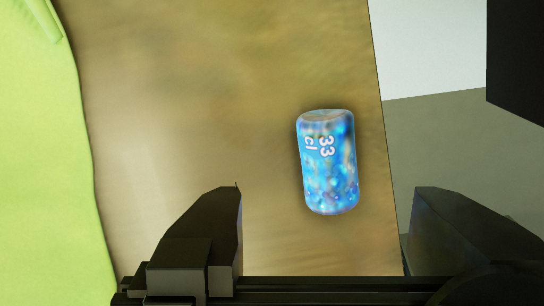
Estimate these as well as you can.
> Checking: how far is the blue cylinder at (332, 185) from point (505, 244)? Roughly is fine. Write numbers in words.
Eight centimetres
> So how far away from us is the blue cylinder at (332, 185) in this picture? Roughly is fine. Write numbers in words.
Eighteen centimetres
> 10 centimetres: is point (272, 141) farther than that from the camera?
Yes
> Can you see whether point (484, 246) or point (109, 11) is farther from the camera?
Point (109, 11)
> If you measured straight from point (176, 50) to point (272, 141) with a ruler, what would you get? Roughly is fine. Write numbers in words.
Five centimetres
> Please estimate how far point (109, 11) lies from point (484, 246). Roughly is fine. Write numbers in words.
Fifteen centimetres
> camera to point (505, 244) distance pls
Roughly is fine. Write numbers in words.
Ten centimetres
